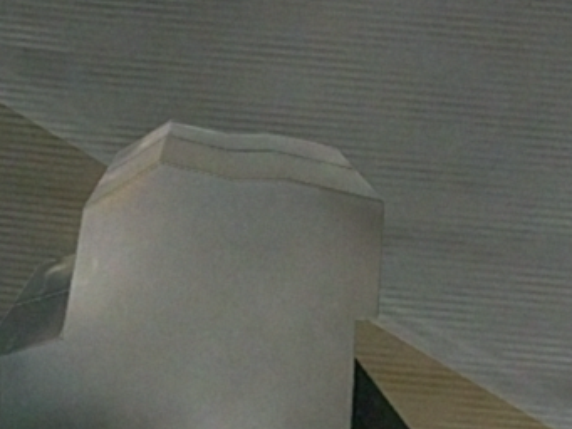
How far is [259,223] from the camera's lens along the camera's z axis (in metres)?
0.072

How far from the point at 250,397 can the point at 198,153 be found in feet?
0.115

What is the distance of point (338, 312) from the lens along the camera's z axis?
0.076 meters

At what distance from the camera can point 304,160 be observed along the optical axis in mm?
84

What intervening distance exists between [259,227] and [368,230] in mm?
15

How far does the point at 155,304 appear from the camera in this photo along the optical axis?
0.235 feet

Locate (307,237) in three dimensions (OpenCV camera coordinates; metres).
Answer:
(0.002, 0.003, 0.074)

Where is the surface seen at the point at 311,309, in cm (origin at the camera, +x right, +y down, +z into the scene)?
(0.2, 1.2, 7.5)

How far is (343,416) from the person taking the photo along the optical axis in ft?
0.259

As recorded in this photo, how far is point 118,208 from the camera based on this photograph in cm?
6.8

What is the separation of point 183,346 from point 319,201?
1.07 inches

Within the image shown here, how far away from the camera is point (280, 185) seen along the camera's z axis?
0.235ft

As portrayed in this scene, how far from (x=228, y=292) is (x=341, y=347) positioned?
17 mm

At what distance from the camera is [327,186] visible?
7.3cm

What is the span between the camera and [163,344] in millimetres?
73

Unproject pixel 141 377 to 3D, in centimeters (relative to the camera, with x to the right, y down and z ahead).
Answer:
(-2.1, 2.2, 7.3)
